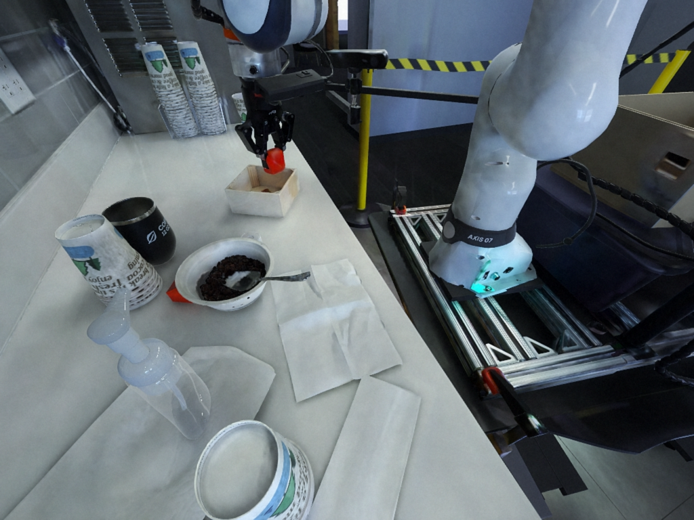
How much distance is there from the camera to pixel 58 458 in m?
0.31

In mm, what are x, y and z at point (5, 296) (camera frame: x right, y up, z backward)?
(-546, -58, -438)

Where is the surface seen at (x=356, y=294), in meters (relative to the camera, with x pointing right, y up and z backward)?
(0.016, -0.060, -0.478)

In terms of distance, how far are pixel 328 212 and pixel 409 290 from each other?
0.27 m

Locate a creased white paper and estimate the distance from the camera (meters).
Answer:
(314, 315), 0.439 meters

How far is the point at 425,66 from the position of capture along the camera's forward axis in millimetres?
1534

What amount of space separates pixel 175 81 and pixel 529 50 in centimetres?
104.1

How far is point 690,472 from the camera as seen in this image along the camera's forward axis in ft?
3.27

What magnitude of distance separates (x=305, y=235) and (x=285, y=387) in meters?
0.33

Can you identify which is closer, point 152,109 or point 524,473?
point 524,473

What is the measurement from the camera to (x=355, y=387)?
14.62 inches

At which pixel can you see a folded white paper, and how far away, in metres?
(373, 451), 0.311 metres

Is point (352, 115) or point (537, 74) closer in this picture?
point (537, 74)

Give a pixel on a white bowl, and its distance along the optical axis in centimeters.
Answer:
(190, 271), 46.3 centimeters

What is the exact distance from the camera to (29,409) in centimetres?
35.0

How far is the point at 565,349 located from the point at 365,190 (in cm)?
168.8

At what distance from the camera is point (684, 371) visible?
0.48 metres

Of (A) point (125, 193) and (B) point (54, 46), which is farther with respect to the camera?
(B) point (54, 46)

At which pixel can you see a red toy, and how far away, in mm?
(274, 167), 616 mm

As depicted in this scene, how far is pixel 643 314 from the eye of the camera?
0.57 meters

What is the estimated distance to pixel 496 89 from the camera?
36.3cm
